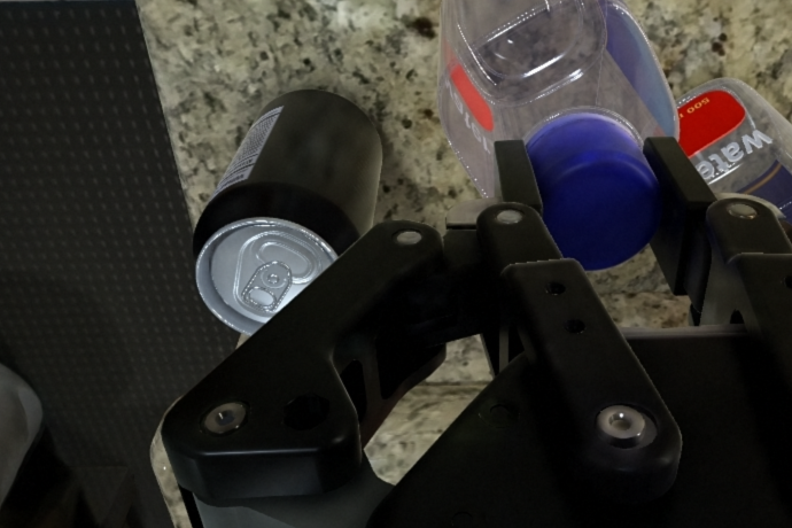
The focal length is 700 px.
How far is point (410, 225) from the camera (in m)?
0.124
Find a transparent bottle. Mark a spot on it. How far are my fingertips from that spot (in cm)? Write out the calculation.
Where the fingertips would meet: at (577, 174), depth ≈ 17.1 cm
Transparent bottle: at (518, 74), depth ≈ 17.6 cm
Ahead = object depth - fingertip depth = 17.6 - 17.1 = 0.5 cm
Right of the fingertips ≈ -1.4 cm
Down from the fingertips ≈ -2.6 cm
Straight-line distance = sqrt(ahead^2 + right^2 + down^2) = sqrt(0.5^2 + (-1.4)^2 + (-2.6)^2) = 3.0 cm
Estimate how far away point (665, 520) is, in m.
0.074
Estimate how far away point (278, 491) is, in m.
0.084
